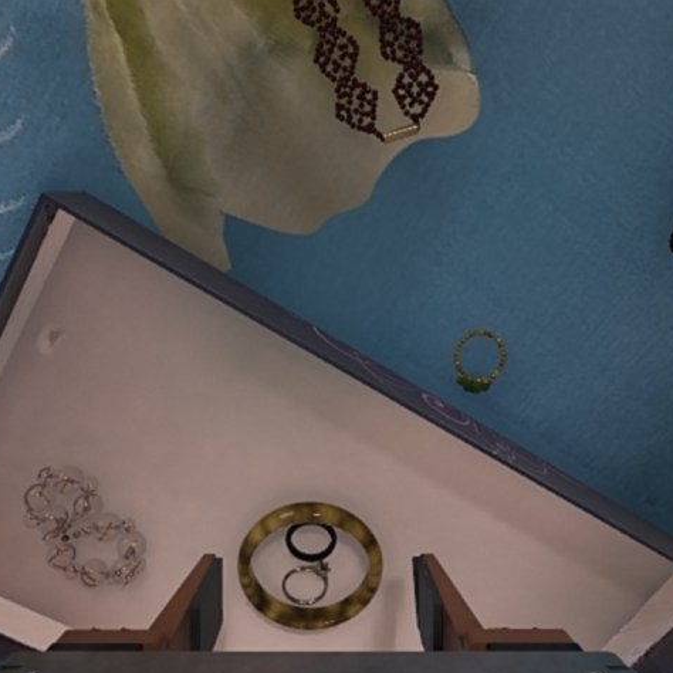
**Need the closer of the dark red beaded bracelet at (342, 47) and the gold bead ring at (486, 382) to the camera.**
dark red beaded bracelet

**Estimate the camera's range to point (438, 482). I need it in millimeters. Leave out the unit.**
228

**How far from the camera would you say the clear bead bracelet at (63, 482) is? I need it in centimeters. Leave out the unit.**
20.8

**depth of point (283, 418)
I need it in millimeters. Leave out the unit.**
217

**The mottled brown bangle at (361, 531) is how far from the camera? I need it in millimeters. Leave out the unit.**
221

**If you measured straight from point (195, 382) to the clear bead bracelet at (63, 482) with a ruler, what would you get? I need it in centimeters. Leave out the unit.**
6.6

